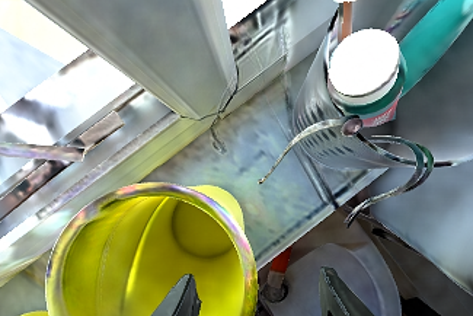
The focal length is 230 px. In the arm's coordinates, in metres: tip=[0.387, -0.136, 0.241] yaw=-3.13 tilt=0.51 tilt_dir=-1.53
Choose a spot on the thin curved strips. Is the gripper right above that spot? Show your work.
Thin curved strips: at (416, 147)
Where the gripper would land: (258, 213)
Gap right in the picture: about 0.086 m
Gap up in the picture: about 0.054 m
Picture right, in the arm's axes = (cos(yaw), sin(yaw)) = (cos(-3.13), sin(-3.13)) = (-1.000, -0.012)
Picture up, in the arm's axes = (-sin(yaw), cos(yaw)) = (0.012, -1.000)
Move = gap right * picture right + gap up * picture up = 0.086 * (-1.000, -0.012) + 0.054 * (0.012, -1.000) = (-0.085, -0.055) m
New position = tip + move = (0.387, -0.136) + (-0.085, -0.055) = (0.302, -0.191) m
Distance to move = sqrt((-0.085)^2 + (-0.055)^2) = 0.101 m
Lined up (within 0.02 m)? 0.101 >= 0.02, so no
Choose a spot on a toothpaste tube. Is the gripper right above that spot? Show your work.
Toothpaste tube: at (354, 61)
Where the gripper would land: (258, 213)
Gap right in the picture: about 0.044 m
Gap up in the picture: about 0.089 m
Picture right, in the arm's axes = (cos(yaw), sin(yaw)) = (cos(-3.13), sin(-3.13)) = (-1.000, -0.012)
Picture up, in the arm's axes = (-sin(yaw), cos(yaw)) = (0.012, -1.000)
Move = gap right * picture right + gap up * picture up = 0.044 * (-1.000, -0.012) + 0.089 * (0.012, -1.000) = (-0.043, -0.090) m
New position = tip + move = (0.387, -0.136) + (-0.043, -0.090) = (0.344, -0.226) m
Distance to move = sqrt((-0.043)^2 + (-0.090)^2) = 0.100 m
Lined up (within 0.02 m)? 0.100 >= 0.02, so no
